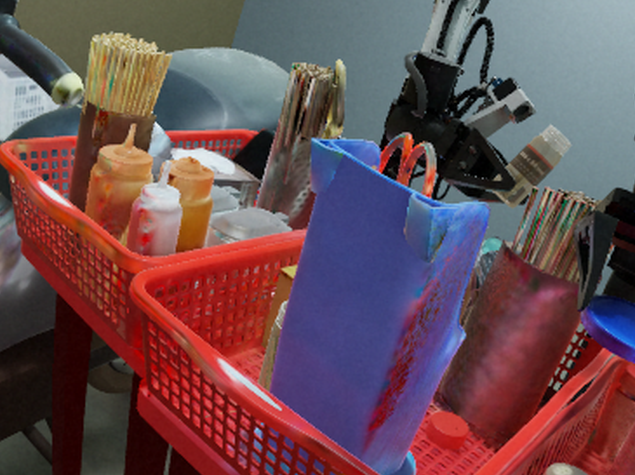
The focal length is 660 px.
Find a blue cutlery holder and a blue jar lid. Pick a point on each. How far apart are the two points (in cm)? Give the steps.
Blue cutlery holder: at (380, 336), depth ≈ 44.1 cm
Blue jar lid: at (630, 322), depth ≈ 52.3 cm
Gap in the image plane ≈ 19.9 cm
Depth gap = 52.3 - 44.1 = 8.2 cm
Distance = sqrt(gap in the image plane^2 + depth gap^2) = sqrt(19.9^2 + 8.2^2) = 21.5 cm
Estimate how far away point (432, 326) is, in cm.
46.7
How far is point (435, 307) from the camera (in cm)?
45.6
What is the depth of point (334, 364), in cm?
47.2
